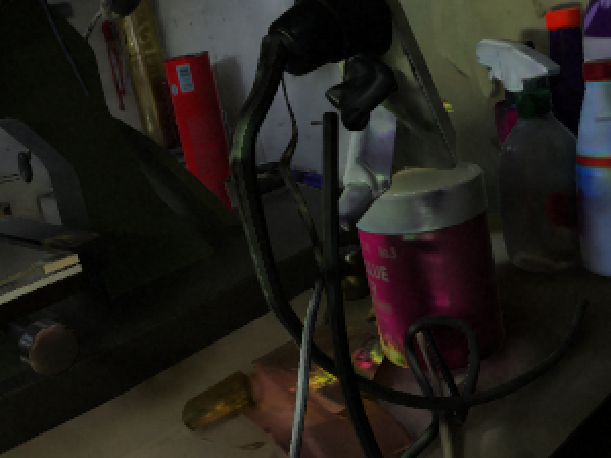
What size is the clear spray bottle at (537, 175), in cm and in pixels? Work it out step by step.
Actual size ≈ 13.5 cm
Edge pixels: (534, 116), (542, 271)
Apparent size = √((542 - 534)² + (271 - 116)²) = 155 px
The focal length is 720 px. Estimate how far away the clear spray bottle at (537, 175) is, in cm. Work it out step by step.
Distance from the camera = focal length × actual size / apparent size = 720 × 13.5 / 155 = 62.7 cm
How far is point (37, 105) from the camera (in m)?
0.653
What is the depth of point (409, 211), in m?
0.481
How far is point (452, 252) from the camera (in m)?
0.486
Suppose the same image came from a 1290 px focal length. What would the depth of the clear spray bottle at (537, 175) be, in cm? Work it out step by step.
Distance from the camera = focal length × actual size / apparent size = 1290 × 13.5 / 155 = 112.4 cm
